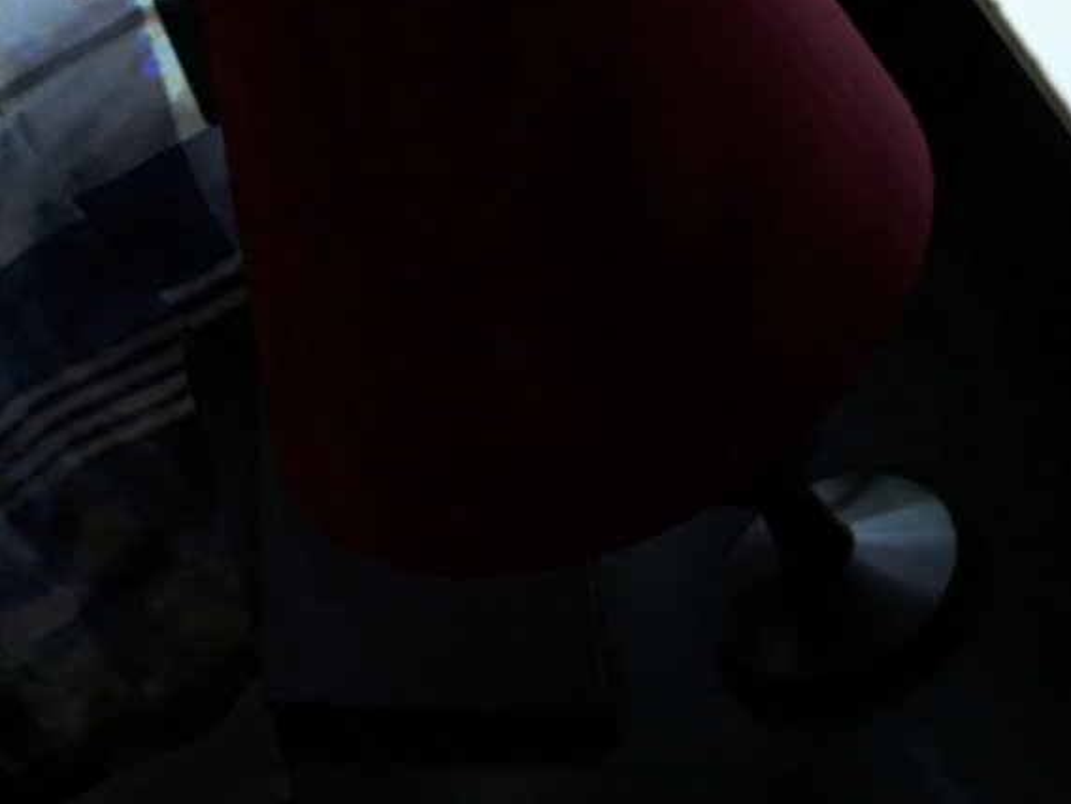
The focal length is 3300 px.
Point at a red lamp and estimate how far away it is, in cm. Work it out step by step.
Position in the image: (606, 121)
Edges: (232, 193), (895, 86)
Size in the image = √((895 − 232)² + (193 − 86)²) = 672 px
Real size ≈ 19.6 cm
Distance from the camera = focal length × real size / size in the image = 3300 × 19.6 / 672 = 96.3 cm
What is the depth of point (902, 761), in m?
1.062
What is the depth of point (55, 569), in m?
1.546
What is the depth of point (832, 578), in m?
1.097
